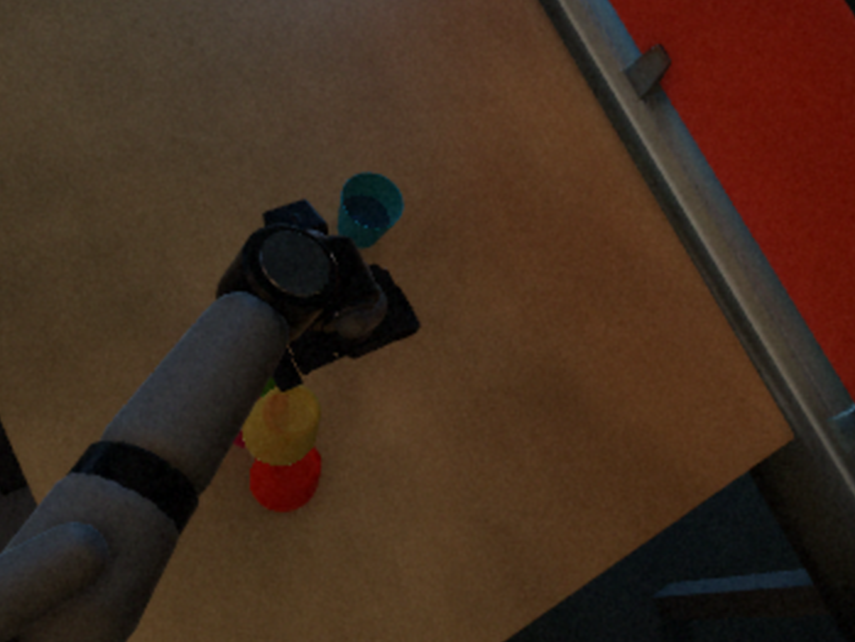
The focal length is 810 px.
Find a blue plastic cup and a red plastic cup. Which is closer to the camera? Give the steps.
Blue plastic cup: at (368, 192), depth ≈ 103.4 cm
Red plastic cup: at (275, 496), depth ≈ 86.2 cm
Compare the depths: 86.2 < 103.4
Closer: red plastic cup
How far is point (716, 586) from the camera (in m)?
1.68
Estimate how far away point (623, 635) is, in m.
1.80
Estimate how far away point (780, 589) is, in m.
1.48
